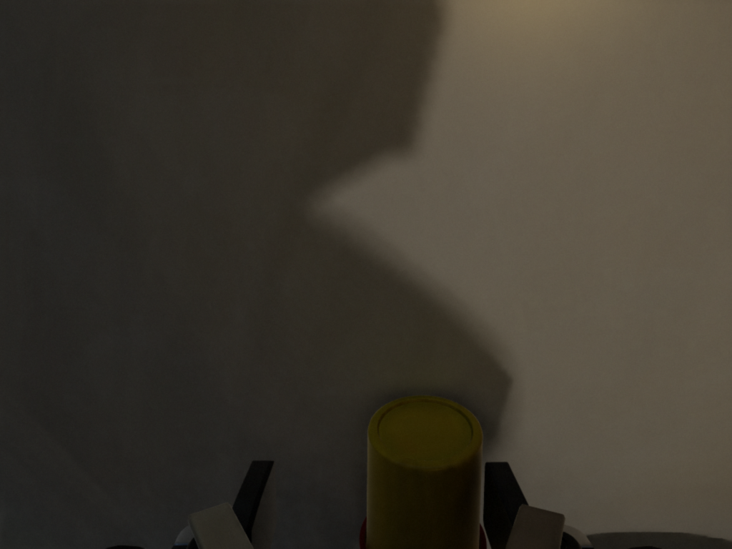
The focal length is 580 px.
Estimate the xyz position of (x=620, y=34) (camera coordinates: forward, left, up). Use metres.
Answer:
(0.146, -0.064, 0.060)

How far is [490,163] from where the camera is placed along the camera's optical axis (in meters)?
0.162

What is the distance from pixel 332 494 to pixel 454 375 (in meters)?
0.072

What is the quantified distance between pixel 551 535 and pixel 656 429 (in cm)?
10.7

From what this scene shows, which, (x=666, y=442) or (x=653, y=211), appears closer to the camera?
(x=653, y=211)

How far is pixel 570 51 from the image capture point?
14.8cm

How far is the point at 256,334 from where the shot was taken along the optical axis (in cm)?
18.9

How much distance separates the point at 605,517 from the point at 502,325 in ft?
0.348

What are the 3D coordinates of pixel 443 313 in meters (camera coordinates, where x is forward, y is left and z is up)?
(0.186, -0.025, -0.012)

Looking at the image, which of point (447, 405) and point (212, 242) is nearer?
point (212, 242)

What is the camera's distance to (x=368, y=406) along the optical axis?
8.04 inches

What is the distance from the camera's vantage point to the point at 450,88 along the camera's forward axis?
0.152m

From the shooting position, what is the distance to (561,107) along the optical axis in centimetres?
15.4

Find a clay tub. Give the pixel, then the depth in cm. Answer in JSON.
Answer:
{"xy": [408, 483], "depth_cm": 17.1}

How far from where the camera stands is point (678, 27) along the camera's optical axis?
0.476 feet

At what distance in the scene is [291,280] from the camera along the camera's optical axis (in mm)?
180

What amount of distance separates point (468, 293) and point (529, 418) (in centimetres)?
5.8

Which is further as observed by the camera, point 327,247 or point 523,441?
point 523,441
